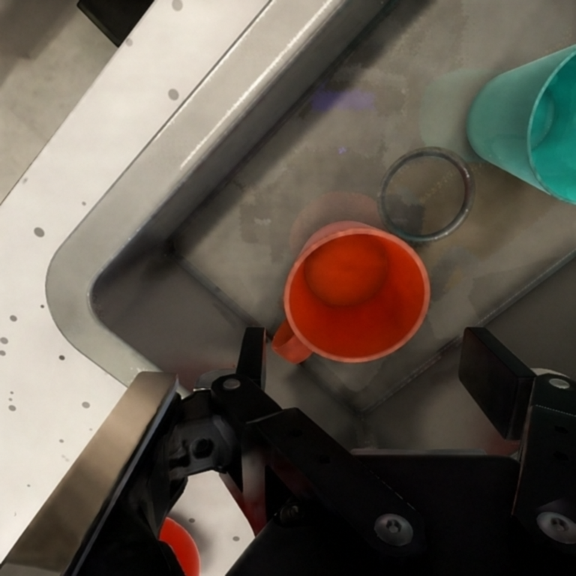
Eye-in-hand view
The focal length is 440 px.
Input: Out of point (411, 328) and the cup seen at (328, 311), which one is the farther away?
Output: The cup seen at (328, 311)
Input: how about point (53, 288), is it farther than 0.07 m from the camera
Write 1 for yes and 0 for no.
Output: 1
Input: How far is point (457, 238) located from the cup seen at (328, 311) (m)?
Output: 0.070 m
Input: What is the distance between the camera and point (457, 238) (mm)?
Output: 208 mm
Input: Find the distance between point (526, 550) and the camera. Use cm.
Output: 6.9 cm
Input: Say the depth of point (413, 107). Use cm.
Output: 18.7 cm
